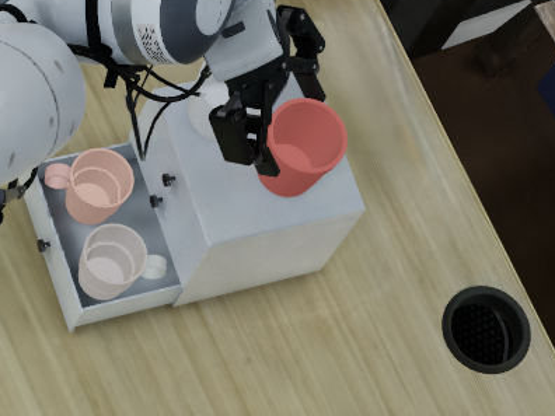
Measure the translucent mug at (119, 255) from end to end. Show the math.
True size: about 6.9 cm
Edge pixels: (78, 274), (145, 245)
Apparent size = sqrt((145 - 78)^2 + (274 - 245)^2) = 73 px
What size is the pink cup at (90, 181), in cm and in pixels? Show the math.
True size: about 7.3 cm
Edge pixels: (66, 201), (123, 157)
Apparent size = sqrt((123 - 66)^2 + (201 - 157)^2) = 72 px
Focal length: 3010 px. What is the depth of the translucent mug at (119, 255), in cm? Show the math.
Distance from the camera = focal length * true size / apparent size = 3010 * 6.9 / 73 = 284.5 cm
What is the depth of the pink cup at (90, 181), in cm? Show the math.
Distance from the camera = focal length * true size / apparent size = 3010 * 7.3 / 72 = 305.2 cm
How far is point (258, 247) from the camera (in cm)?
284.7
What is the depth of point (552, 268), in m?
3.503
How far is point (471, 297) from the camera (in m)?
3.041
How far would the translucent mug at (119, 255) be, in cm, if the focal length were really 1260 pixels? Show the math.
Distance from the camera = focal length * true size / apparent size = 1260 * 6.9 / 73 = 119.1 cm
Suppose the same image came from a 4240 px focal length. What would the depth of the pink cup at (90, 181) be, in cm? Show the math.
Distance from the camera = focal length * true size / apparent size = 4240 * 7.3 / 72 = 429.9 cm
